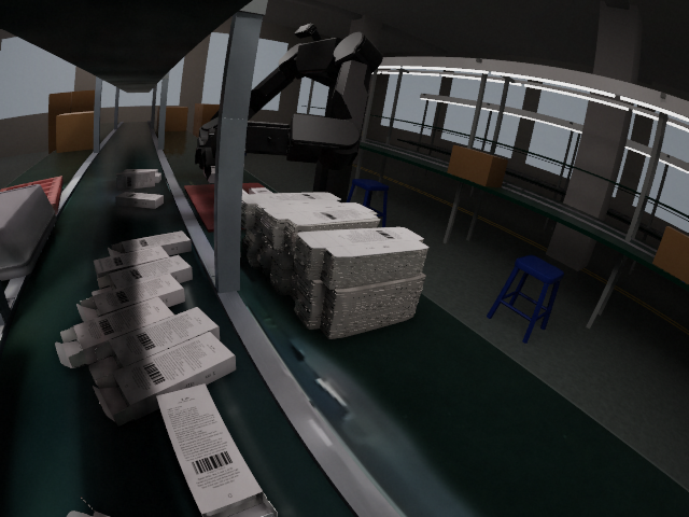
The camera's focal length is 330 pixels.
Under 0.12 m from the camera, the white box at (x=202, y=437)? (Y/N) N
Under 0.28 m from the camera, the point at (x=120, y=28)? (Y/N) N
Under 1 m from the camera, the point at (x=278, y=233)? (Y/N) Y
